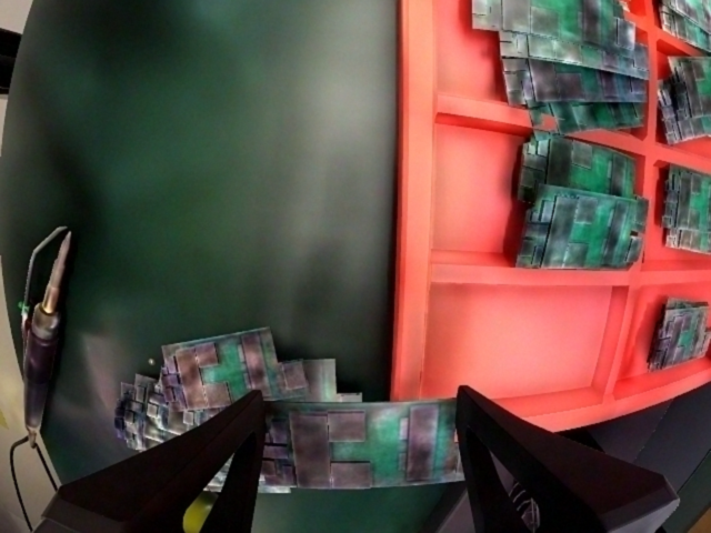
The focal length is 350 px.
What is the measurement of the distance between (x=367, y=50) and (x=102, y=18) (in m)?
0.144

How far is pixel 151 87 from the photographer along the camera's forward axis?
5.32 inches

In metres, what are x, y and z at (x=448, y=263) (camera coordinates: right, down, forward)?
(0.040, -0.001, 0.148)

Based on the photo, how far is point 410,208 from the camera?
0.137 meters

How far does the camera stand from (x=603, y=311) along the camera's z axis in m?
0.163

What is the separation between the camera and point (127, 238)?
0.156m

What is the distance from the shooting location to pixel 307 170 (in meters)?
0.153

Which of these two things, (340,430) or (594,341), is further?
(594,341)

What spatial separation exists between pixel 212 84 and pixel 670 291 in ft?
0.937

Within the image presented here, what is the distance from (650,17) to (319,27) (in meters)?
0.188

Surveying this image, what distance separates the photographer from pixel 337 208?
0.159 meters

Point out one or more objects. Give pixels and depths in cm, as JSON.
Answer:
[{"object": "circuit board", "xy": [296, 433], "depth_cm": 11.0}, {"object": "soldering iron", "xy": [37, 344], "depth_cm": 14.7}]

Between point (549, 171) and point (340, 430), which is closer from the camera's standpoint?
point (340, 430)

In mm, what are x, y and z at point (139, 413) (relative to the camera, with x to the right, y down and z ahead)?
(-129, 88, 170)

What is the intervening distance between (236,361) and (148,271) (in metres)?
0.066

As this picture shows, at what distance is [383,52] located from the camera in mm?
139

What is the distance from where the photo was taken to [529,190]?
5.62 inches

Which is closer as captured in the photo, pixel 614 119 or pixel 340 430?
pixel 340 430
